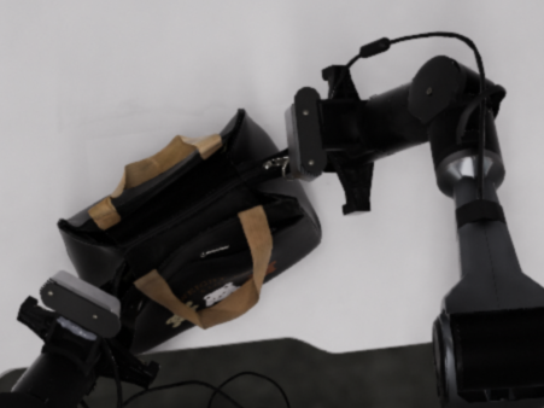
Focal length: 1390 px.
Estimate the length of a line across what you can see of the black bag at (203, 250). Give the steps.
Real size ~ 20.2 cm
Endpoints: (149, 157), (241, 314)
Size in the image = sqrt((241 - 149)**2 + (314 - 157)**2) = 182 px
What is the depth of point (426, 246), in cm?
153.5
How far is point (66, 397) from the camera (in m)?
1.25
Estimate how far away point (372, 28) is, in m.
1.57
